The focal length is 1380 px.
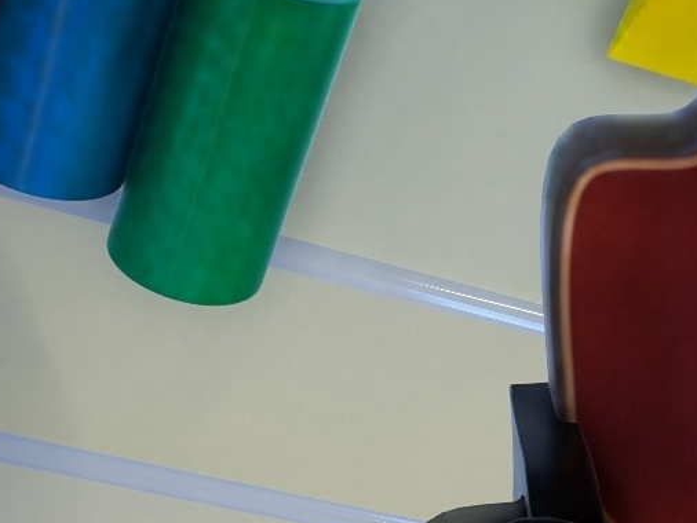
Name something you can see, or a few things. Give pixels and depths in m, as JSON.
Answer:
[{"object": "green cylinder block", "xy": [222, 128], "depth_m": 0.230}]

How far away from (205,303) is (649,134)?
0.12 m

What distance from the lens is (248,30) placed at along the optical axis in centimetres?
22.2

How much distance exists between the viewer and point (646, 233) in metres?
0.14

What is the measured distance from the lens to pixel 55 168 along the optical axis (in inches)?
9.11

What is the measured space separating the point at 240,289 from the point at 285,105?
3.8 centimetres

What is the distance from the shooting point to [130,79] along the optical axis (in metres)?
0.23

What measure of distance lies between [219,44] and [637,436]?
104 mm

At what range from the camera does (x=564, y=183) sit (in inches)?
5.56

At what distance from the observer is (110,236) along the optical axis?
0.25 metres

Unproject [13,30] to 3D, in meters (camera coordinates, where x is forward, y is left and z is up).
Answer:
(0.222, 0.053, 0.037)

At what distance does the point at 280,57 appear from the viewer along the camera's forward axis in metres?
0.22

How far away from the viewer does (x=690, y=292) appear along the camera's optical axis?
0.14 metres

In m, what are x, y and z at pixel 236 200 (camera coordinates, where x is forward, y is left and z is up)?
(0.237, 0.019, 0.010)
